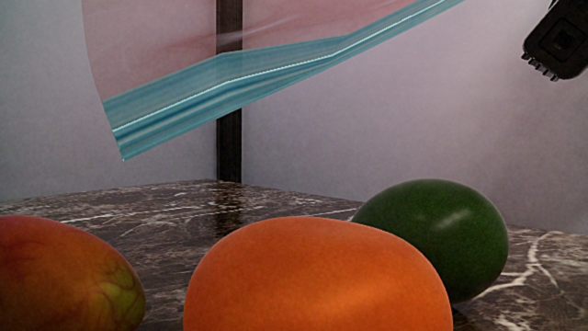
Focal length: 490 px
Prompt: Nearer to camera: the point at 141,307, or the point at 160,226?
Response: the point at 141,307

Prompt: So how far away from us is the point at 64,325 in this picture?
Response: 168 mm

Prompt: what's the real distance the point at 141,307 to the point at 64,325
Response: 26 mm

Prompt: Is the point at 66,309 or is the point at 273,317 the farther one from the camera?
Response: the point at 66,309

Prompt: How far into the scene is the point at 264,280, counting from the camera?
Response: 126 mm

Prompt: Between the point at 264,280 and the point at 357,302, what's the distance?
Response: 25 mm

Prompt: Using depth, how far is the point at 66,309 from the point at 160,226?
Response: 248 mm

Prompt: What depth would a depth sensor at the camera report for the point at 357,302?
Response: 119 mm

